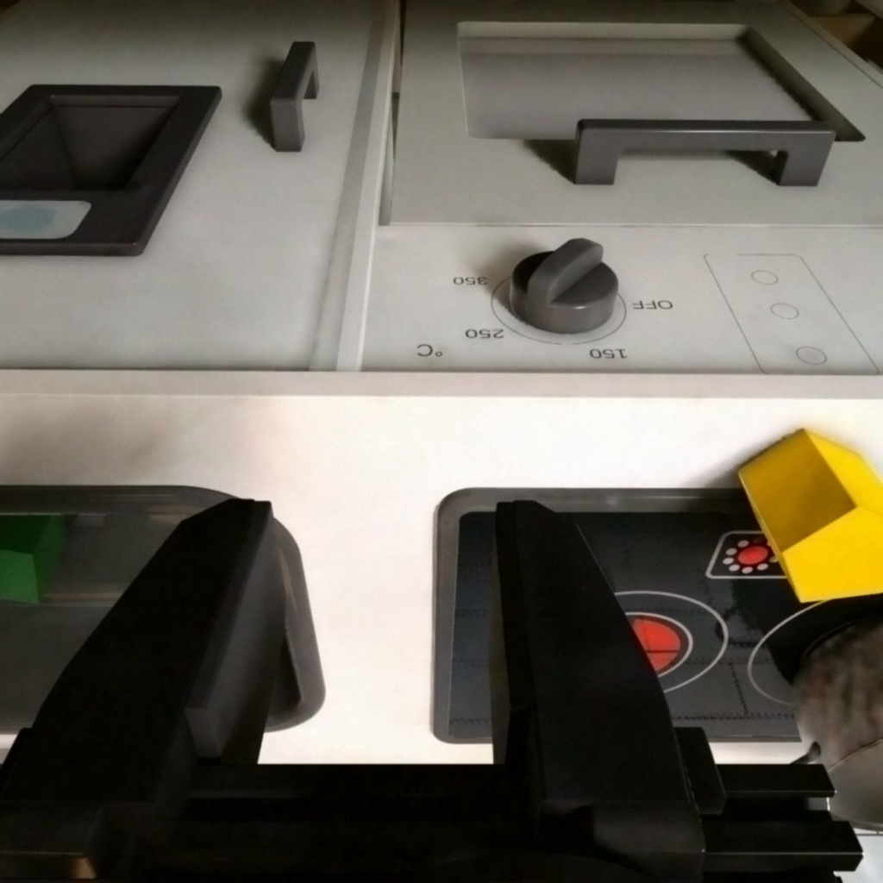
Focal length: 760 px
**What is the remaining forward travel for the fingers to reach point [210, 271]? (Unit: centimeters) Round it.**
about 20 cm

**Exercise: find the lateral displacement from the fingertips to the oven knob at pixel [550, 301]. (Unit: centimeters) Round it.**
5 cm right

**Would the tool's pointing direction hit within 3 cm of point [550, 304]? Reply YES or NO.**
NO

**the yellow block at pixel [841, 550] less than 25 cm from the end effector fingertips
Reply YES or NO.**
YES

**Distance from the end of the fingers to point [345, 341], please. (Unit: centimeters) Round it.**
about 16 cm

**From the wrist camera, does point [210, 271] show up left or right of the gripper?**
left

